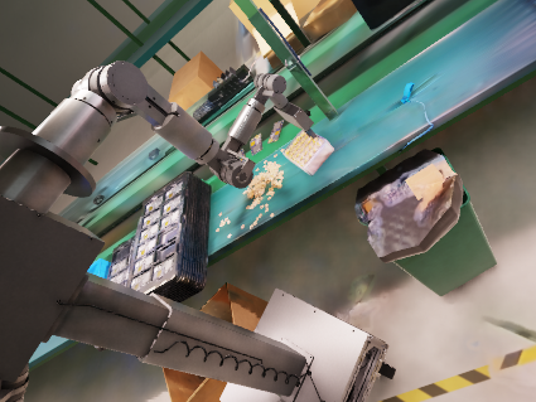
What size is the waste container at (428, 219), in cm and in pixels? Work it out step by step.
Real size ≈ 35.7 cm
Opposite edges: (367, 235), (460, 176)
Size in the image = √((460 - 367)² + (235 - 176)²) = 110 px
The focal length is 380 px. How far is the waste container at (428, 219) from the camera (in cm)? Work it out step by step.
Depth = focal length · real size / size in the image = 380 · 35.7 / 110 = 123.3 cm
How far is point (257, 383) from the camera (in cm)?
125.8
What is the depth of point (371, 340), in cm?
137.7
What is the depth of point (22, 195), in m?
0.747
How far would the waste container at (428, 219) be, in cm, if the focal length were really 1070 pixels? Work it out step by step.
Depth = focal length · real size / size in the image = 1070 · 35.7 / 110 = 347.3 cm
